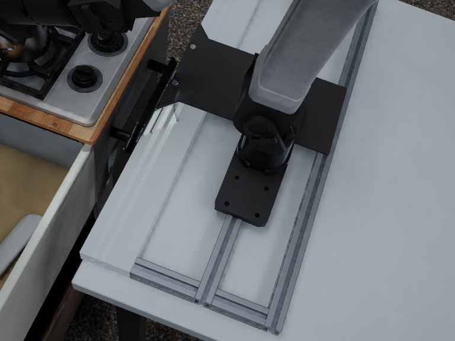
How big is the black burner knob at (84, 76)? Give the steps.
Actual span ≈ 3.5 cm
Edge pixels: (71, 76), (97, 76)
Span in the image = 97 - 71 = 26 px
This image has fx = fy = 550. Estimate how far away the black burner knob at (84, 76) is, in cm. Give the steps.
Depth = focal length · actual span / span in the image = 550 · 3.5 / 26 = 74.0 cm
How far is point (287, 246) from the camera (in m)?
0.684
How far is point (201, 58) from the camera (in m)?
0.789
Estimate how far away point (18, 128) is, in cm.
77.8
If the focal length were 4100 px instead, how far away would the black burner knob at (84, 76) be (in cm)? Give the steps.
Depth = focal length · actual span / span in the image = 4100 · 3.5 / 26 = 551.9 cm
